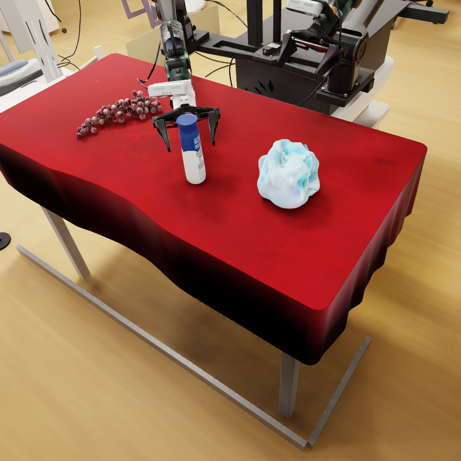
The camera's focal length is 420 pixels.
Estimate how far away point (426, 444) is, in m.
1.292
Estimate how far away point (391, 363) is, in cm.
147.4
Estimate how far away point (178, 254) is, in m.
0.988
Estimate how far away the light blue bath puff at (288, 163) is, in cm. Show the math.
Real size: about 15.9 cm
Edge pixels: (288, 139), (288, 208)
Size in the image = 208 - 139 = 69 px
Depth = focal length * real size / size in the image = 420 * 15.9 / 69 = 96.8 cm
